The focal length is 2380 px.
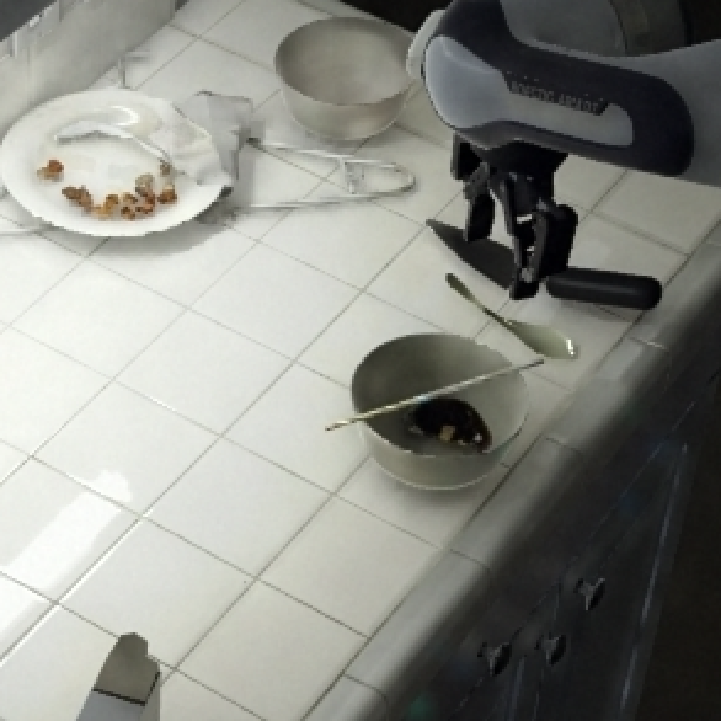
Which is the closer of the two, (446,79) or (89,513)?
(446,79)

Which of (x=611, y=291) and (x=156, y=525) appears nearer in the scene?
(x=156, y=525)

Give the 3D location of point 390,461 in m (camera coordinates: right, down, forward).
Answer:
(0.024, 0.081, 1.905)

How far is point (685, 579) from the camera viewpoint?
3140 millimetres

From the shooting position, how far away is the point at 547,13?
5.028 ft

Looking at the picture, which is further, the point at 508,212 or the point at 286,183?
the point at 286,183

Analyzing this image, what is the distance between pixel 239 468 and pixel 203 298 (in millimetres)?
207

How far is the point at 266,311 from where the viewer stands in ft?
6.83

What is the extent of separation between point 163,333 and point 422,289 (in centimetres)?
23.8

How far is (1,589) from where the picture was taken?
6.011 ft

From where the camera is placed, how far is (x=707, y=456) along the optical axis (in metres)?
3.31

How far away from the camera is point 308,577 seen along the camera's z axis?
1.86 meters

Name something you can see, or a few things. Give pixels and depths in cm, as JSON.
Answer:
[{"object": "bowl", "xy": [367, 92], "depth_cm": 230.9}, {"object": "crumpled paper towel", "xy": [195, 129], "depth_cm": 212.3}, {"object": "spoon", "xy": [559, 343], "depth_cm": 207.2}, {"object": "black handled cake server", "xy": [628, 289], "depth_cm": 206.6}]

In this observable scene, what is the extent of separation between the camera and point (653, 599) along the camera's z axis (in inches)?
100.82

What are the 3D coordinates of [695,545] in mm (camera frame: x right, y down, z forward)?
(445, 245, 3186)

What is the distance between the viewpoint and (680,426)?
2.32 metres

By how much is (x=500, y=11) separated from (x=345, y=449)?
54.3cm

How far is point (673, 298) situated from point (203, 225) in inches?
16.87
